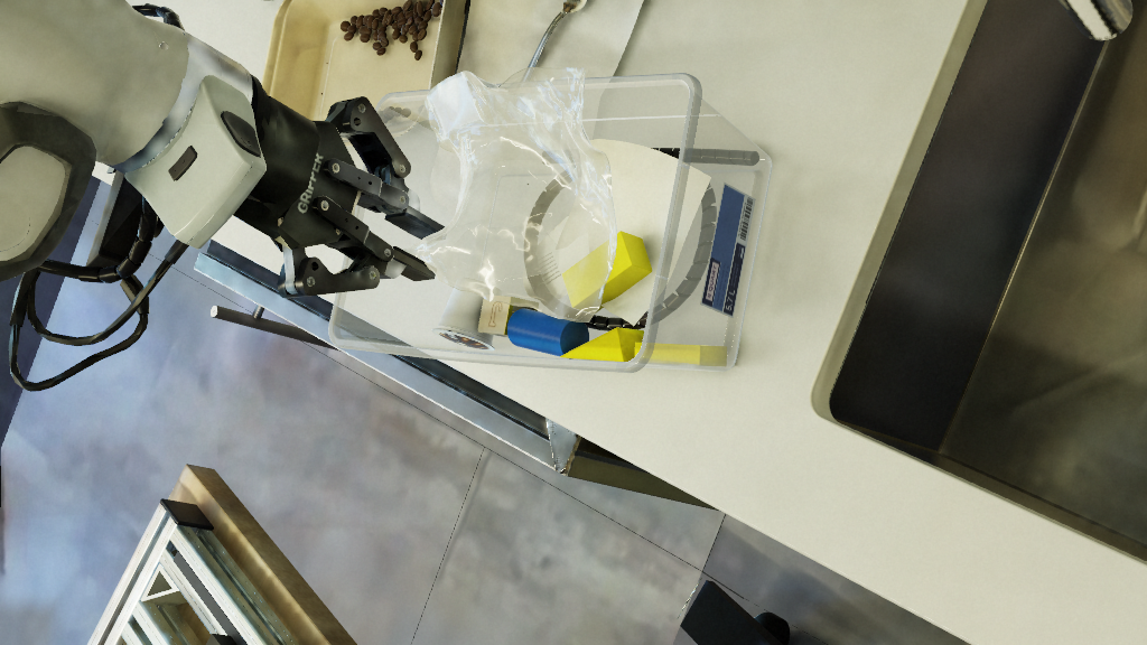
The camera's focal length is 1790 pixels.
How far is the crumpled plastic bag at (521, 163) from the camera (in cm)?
110.6
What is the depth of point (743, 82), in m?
1.273
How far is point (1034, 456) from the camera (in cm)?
123.1
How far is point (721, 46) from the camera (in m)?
1.295
